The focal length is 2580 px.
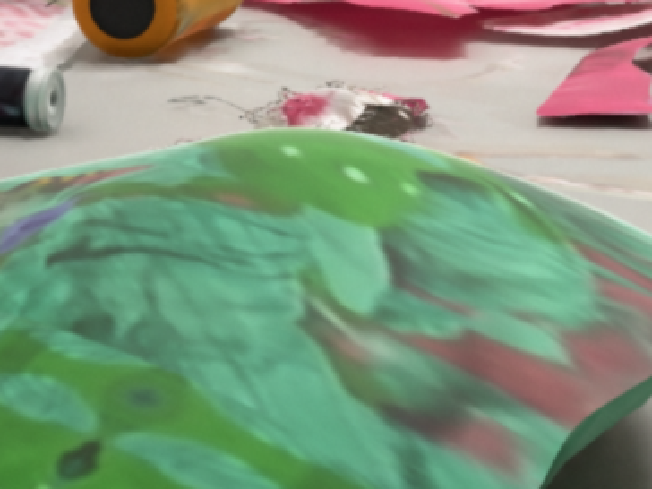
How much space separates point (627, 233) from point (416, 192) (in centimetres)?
4.4

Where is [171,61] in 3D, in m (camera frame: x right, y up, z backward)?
(-0.056, 0.067, -0.939)

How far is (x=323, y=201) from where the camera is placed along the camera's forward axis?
0.52m

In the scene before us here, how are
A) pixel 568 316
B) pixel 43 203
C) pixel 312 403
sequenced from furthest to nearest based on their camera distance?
pixel 43 203, pixel 568 316, pixel 312 403

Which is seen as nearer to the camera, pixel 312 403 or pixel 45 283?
pixel 312 403

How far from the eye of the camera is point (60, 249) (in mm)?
502

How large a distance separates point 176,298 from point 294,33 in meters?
0.55

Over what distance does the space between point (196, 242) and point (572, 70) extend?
42.5cm

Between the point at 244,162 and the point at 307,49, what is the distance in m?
0.43

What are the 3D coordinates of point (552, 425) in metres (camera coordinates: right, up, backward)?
(0.036, -0.029, -0.410)

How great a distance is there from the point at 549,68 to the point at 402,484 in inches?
22.28

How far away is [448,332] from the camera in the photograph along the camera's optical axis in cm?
44.6

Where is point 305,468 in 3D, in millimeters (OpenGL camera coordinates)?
(-3, -33, -385)

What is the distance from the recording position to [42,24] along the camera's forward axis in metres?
1.01

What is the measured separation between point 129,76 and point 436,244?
1.400ft

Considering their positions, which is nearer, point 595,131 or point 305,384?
point 305,384

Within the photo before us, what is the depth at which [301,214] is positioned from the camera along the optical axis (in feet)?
1.67

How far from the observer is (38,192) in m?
0.56

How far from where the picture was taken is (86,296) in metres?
0.47

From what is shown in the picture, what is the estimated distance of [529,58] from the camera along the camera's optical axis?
956 mm

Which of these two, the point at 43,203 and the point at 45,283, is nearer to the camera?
the point at 45,283

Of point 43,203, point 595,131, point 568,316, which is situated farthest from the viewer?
point 595,131

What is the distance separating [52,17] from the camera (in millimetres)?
1028
